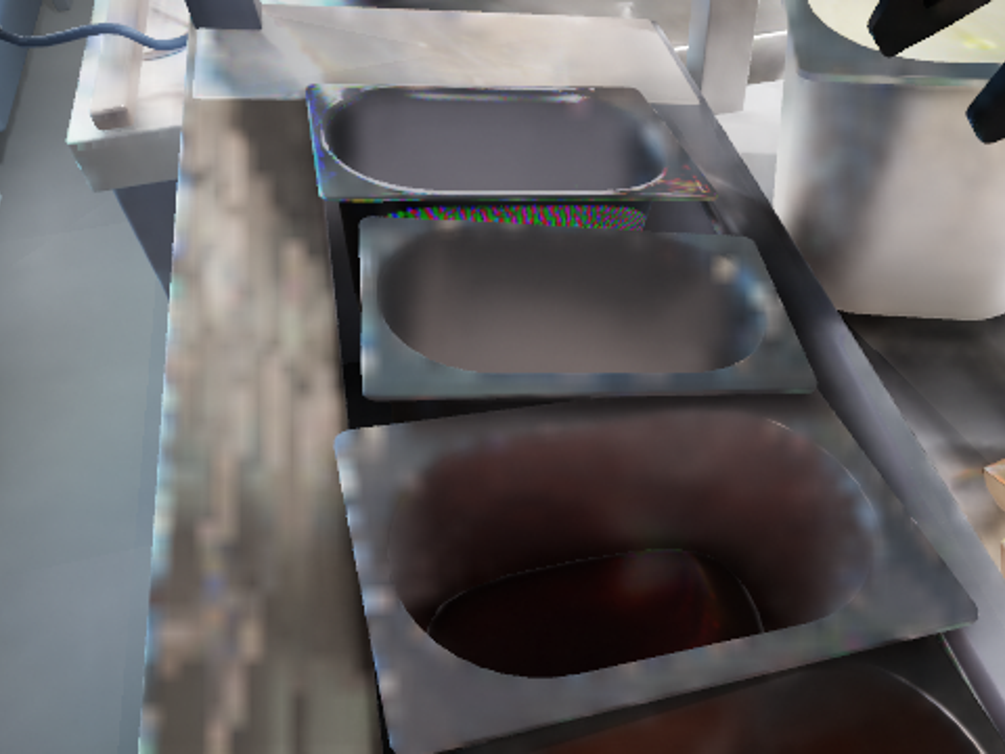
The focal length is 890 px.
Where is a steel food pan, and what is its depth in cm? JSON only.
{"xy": [635, 315], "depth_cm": 39.8}
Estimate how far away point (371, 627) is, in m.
0.234
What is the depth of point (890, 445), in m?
0.325
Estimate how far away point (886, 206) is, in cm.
37.6
